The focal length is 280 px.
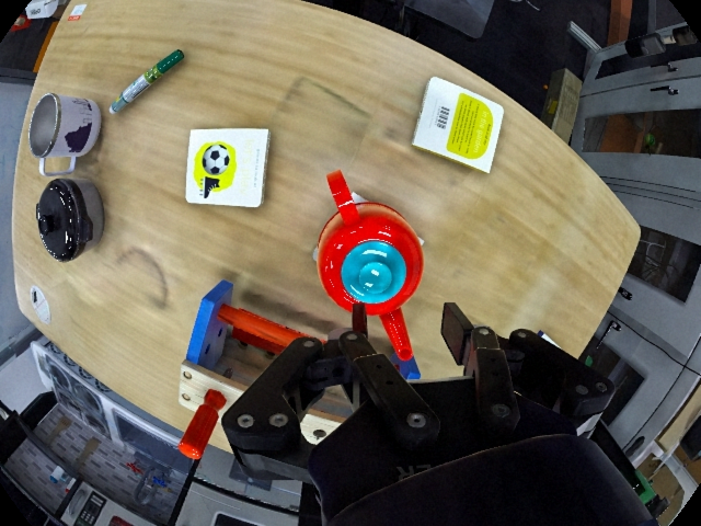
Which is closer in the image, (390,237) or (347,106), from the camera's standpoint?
(390,237)

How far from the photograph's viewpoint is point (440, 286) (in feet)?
1.163

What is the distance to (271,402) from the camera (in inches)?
3.09

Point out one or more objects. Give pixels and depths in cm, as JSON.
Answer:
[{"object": "black pot lid", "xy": [53, 198], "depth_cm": 23.2}, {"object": "white drink container", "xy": [76, 127], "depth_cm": 22.1}, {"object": "green marker", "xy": [153, 73], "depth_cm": 24.6}, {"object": "teal teapot lid", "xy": [374, 263], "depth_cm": 22.7}, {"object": "white book", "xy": [217, 167], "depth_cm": 29.3}, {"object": "red teapot", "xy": [351, 215], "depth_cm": 22.7}]

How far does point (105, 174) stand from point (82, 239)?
103 mm

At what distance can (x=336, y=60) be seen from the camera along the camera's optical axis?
27.2 centimetres

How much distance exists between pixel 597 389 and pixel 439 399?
0.203 ft

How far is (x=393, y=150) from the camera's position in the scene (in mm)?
306

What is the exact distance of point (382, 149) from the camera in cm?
30.5

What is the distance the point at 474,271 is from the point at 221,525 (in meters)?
0.730

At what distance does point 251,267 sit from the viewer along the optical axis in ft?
1.124

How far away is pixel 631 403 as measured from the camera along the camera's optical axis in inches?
18.52

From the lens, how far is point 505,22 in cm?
91.7

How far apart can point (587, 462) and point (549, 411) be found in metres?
0.051

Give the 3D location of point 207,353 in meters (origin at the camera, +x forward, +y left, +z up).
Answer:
(0.288, 0.164, -0.104)

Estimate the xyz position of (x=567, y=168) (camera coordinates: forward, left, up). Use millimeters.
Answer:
(308, -311, 135)

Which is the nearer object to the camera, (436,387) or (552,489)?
(552,489)

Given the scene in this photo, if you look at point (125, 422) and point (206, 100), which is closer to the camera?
point (206, 100)
